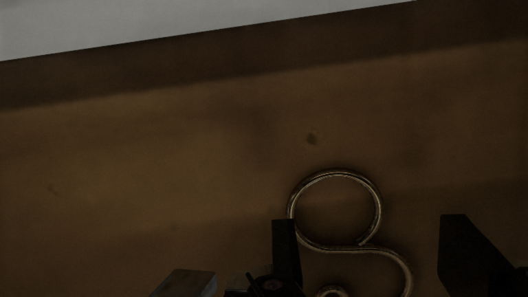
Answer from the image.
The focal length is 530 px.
how much do i slide the jaws over and up or down so they're lined up on the metal wire hook
Answer: 0.5 cm right, 1.2 cm up
Gripper-to-point 403,91 alignment offset, please.
Answer: 1.5 cm right, 4.5 cm up
from the fingertips, is point 436,295 under 9.2 cm away
Answer: yes
Please tell me how far I should go up or down in the tool frame to center on point 36,262.
Answer: 2.3 cm down
In which direction and by how much should the end effector translate sideways to align with point 36,262?
Answer: 11.9 cm left
